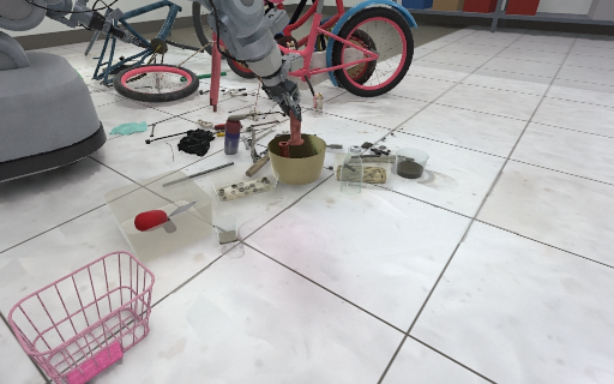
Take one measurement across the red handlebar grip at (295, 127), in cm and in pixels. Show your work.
Physical size ≈ 7.3 cm
Opposite edges: (295, 117), (295, 145)
Apparent size = 145 − 117 = 28 px
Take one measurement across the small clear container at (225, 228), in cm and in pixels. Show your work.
Physical size ≈ 6.4 cm
Opposite edges: (224, 215), (227, 243)
Apparent size = √((227 − 224)² + (243 − 215)²) = 28 px
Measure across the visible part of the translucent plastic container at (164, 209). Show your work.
Physical size ≈ 21.3 cm
Opposite edges: (121, 230), (204, 192)
Apparent size = √((204 − 121)² + (230 − 192)²) = 91 px
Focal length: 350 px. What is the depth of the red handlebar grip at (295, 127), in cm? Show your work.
Distance from the camera = focal length × physical size / apparent size = 350 × 7.3 / 28 = 91.2 cm
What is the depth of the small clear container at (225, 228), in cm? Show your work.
Distance from the camera = focal length × physical size / apparent size = 350 × 6.4 / 28 = 80.0 cm
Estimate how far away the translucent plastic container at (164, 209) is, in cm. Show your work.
Distance from the camera = focal length × physical size / apparent size = 350 × 21.3 / 91 = 81.9 cm
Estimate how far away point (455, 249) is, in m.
0.740
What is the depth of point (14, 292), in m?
0.649
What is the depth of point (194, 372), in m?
0.517
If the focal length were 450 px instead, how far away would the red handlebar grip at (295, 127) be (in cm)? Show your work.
Distance from the camera = focal length × physical size / apparent size = 450 × 7.3 / 28 = 117.3 cm
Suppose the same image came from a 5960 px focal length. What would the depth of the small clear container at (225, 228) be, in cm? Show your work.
Distance from the camera = focal length × physical size / apparent size = 5960 × 6.4 / 28 = 1362.3 cm
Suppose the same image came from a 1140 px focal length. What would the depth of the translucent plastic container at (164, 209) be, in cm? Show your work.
Distance from the camera = focal length × physical size / apparent size = 1140 × 21.3 / 91 = 266.8 cm
